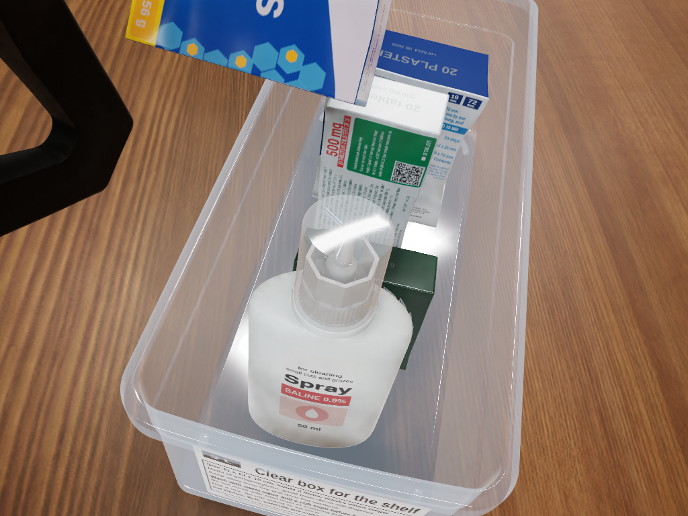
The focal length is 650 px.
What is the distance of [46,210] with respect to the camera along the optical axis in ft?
0.34

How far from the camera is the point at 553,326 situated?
1.196 ft

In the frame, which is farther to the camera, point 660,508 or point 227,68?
point 227,68

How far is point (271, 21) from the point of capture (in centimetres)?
20.3

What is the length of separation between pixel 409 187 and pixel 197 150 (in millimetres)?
172

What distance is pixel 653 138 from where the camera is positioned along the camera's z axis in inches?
19.01

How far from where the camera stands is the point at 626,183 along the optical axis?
44.8 centimetres

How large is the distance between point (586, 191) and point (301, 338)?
0.935ft

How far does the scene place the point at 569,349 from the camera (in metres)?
0.36

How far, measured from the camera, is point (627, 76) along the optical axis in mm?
530

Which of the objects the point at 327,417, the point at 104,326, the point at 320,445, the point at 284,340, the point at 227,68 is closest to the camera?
the point at 284,340

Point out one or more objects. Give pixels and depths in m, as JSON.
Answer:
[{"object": "white bottle", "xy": [297, 406], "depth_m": 0.268}]

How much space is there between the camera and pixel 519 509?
298mm

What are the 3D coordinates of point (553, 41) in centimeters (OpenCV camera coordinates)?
(17.7, -18.2, 54.8)

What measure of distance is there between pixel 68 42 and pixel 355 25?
12.4cm

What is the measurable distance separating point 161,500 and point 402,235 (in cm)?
16.8

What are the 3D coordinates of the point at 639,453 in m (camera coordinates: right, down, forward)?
(0.147, 0.097, 0.323)

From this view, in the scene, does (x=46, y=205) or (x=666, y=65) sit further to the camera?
(x=666, y=65)
